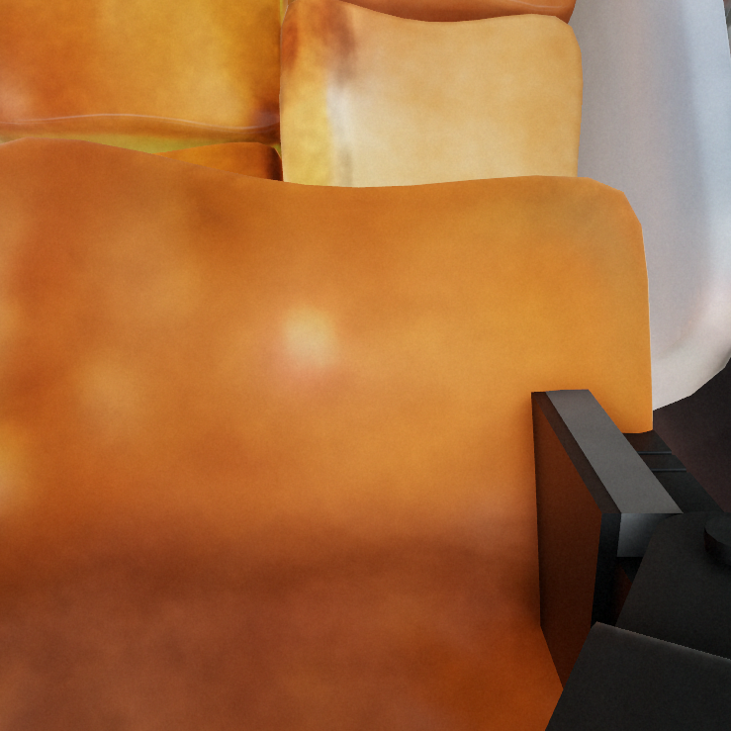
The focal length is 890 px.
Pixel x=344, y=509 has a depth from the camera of 3.8 in.
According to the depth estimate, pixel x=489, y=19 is 8.6 in from the camera.
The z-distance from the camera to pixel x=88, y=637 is 3.6 in.
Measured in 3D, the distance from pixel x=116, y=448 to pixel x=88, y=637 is 0.8 in.
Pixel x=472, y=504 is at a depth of 3.8 in.
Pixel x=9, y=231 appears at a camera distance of 4.0 in.
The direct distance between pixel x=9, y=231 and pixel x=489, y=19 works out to 6.0 in.
